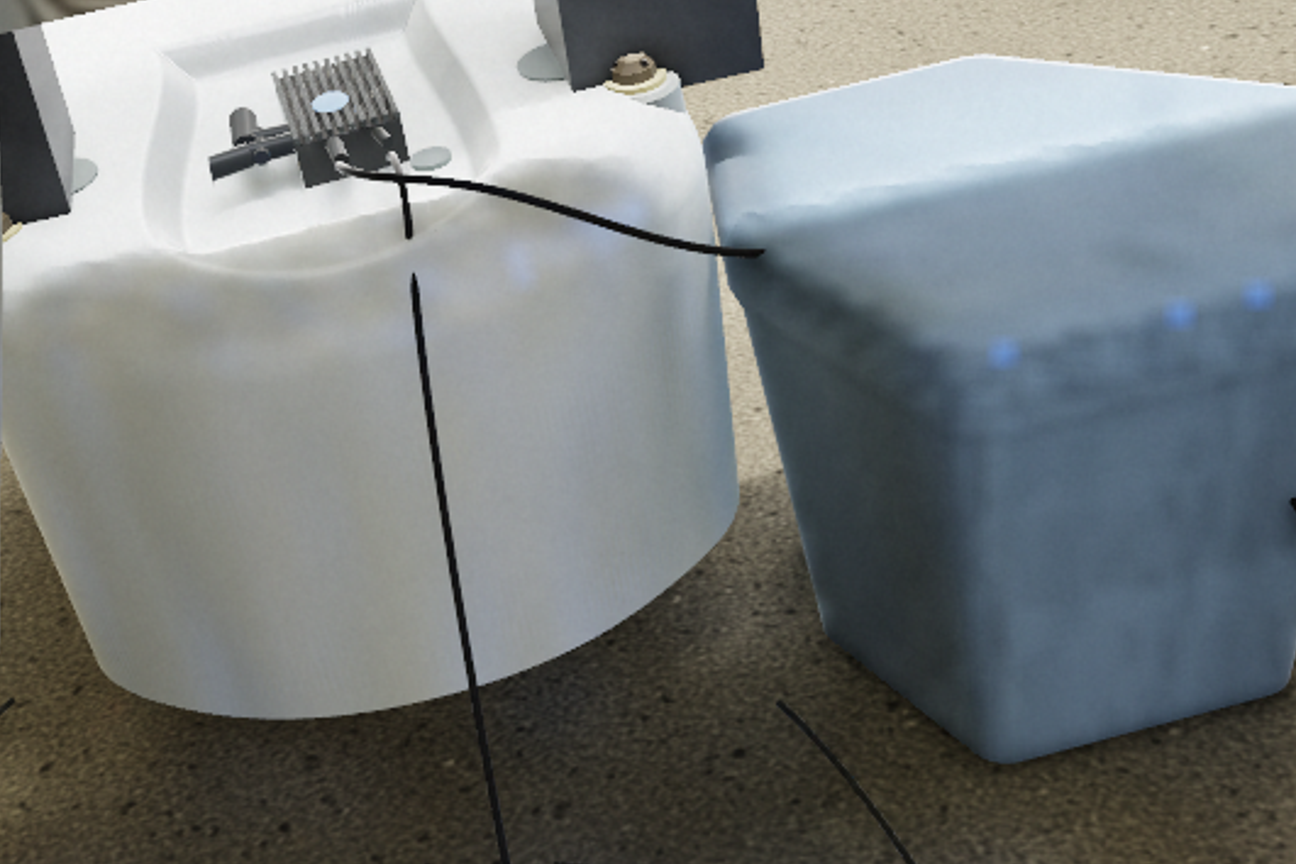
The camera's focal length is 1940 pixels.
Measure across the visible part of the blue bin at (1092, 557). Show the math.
Actual size ~ 49.2 cm
Opposite edges: (1024, 58), (1184, 717)
Apparent size = sqrt((1184 - 1024)**2 + (717 - 58)**2) = 678 px
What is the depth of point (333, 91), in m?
1.438
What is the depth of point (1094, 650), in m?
1.309
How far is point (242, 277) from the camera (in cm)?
124.4
